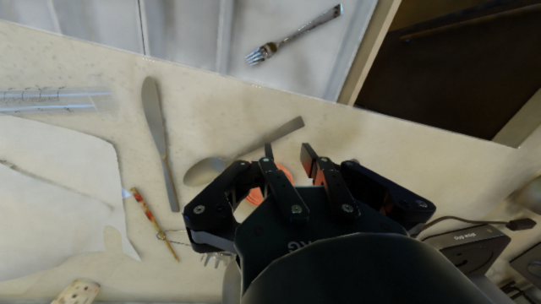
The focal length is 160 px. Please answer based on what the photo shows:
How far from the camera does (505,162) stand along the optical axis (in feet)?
0.953

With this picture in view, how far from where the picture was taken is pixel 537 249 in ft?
1.403

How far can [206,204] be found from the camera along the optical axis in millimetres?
80

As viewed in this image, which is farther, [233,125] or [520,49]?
[520,49]

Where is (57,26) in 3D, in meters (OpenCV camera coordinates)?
(-0.338, -0.199, 0.247)

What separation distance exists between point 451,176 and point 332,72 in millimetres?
309

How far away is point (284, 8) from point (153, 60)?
9.87 inches

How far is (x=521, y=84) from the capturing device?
29.9 cm

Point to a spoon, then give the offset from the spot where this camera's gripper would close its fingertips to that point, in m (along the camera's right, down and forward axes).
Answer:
(215, 165), offset (-0.105, 0.024, 0.076)

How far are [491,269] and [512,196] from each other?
0.368 metres

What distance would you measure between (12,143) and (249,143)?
1.055 ft

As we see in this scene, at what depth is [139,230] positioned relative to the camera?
1.014 feet

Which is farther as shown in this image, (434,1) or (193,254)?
(434,1)

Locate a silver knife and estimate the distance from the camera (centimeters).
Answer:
(147, 84), 18.7 centimeters

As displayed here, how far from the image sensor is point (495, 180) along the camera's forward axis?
1.019ft

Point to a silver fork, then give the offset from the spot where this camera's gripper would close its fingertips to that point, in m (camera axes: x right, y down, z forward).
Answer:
[272,47], offset (-0.012, -0.206, 0.138)

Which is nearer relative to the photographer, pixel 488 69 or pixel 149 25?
pixel 149 25

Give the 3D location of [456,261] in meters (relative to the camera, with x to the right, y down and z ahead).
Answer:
(0.445, 0.262, 0.375)

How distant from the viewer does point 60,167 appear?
0.233 m

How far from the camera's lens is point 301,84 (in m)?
0.353
